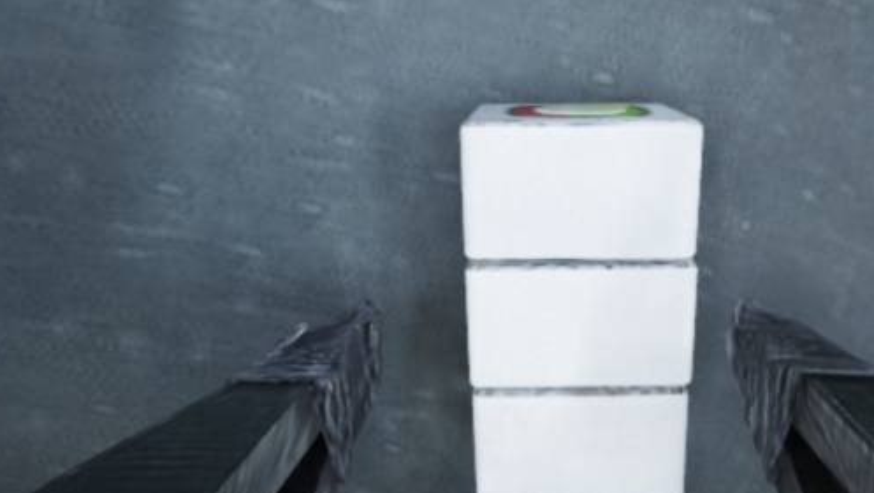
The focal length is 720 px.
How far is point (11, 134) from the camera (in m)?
0.15
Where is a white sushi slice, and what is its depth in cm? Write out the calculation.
Pixel: (554, 316)
Endpoints: (467, 324), (694, 322)
Size in pixels = √((694 − 467)² + (324 − 322)²) = 227 px
Physical size ≈ 3.6 cm
Depth = focal length × physical size / size in pixels = 720 × 3.6 / 227 = 11.4 cm
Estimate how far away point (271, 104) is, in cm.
14.4
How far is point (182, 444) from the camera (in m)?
0.09
